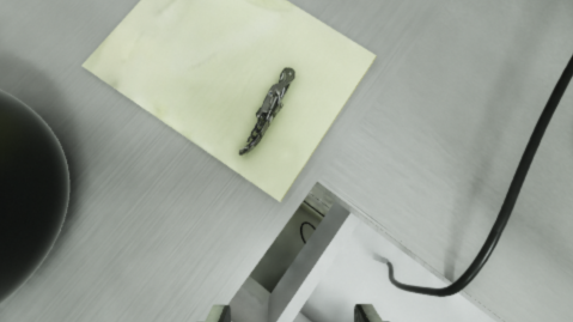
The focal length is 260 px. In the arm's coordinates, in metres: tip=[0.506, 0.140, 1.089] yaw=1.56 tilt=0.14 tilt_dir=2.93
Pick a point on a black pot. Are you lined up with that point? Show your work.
Black pot: pixel (26, 234)
Where the gripper would land: (275, 210)
Error right in the picture ≈ -0.209 m
Error up in the picture ≈ 0.023 m (measured in the arm's xy plane; from this camera angle, the point appears below the landing spot)
Picture right, in the arm's axes = (cos(yaw), sin(yaw)) = (cos(1.56), sin(1.56)) = (0.011, 1.000)
Picture up, in the arm's axes = (-sin(yaw), cos(yaw)) = (-1.000, 0.011)
Move = error right * picture right + error up * picture up = -0.209 * (0.011, 1.000) + 0.023 * (-1.000, 0.011) = (-0.025, -0.209) m
New position = tip + move = (0.506, 0.140) + (-0.025, -0.209) = (0.481, -0.069) m
Distance to move = sqrt((-0.025)^2 + (-0.209)^2) = 0.210 m
Lined up (within 0.02 m)? 0.210 >= 0.02, so no
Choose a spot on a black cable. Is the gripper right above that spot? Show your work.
Black cable: pixel (475, 267)
Where the gripper would land: (275, 210)
Error right in the picture ≈ 0.183 m
Error up in the picture ≈ -0.014 m
Picture right, in the arm's axes = (cos(yaw), sin(yaw)) = (cos(1.56), sin(1.56)) = (0.011, 1.000)
Picture up, in the arm's axes = (-sin(yaw), cos(yaw)) = (-1.000, 0.011)
Move = error right * picture right + error up * picture up = 0.183 * (0.011, 1.000) + (-0.014) * (-1.000, 0.011) = (0.016, 0.183) m
New position = tip + move = (0.506, 0.140) + (0.016, 0.183) = (0.522, 0.323) m
Distance to move = sqrt(0.016^2 + 0.183^2) = 0.184 m
Lined up (within 0.02 m)? 0.184 >= 0.02, so no
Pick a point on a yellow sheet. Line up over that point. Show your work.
Yellow sheet: pixel (199, 58)
Where the gripper would land: (275, 210)
Error right in the picture ≈ -0.097 m
Error up in the picture ≈ 0.215 m
Picture right, in the arm's axes = (cos(yaw), sin(yaw)) = (cos(1.56), sin(1.56)) = (0.011, 1.000)
Picture up, in the arm's axes = (-sin(yaw), cos(yaw)) = (-1.000, 0.011)
Move = error right * picture right + error up * picture up = -0.097 * (0.011, 1.000) + 0.215 * (-1.000, 0.011) = (-0.216, -0.095) m
New position = tip + move = (0.506, 0.140) + (-0.216, -0.095) = (0.290, 0.045) m
Distance to move = sqrt((-0.216)^2 + (-0.095)^2) = 0.236 m
Already lined up (within 0.02 m)? 0.236 >= 0.02, so no
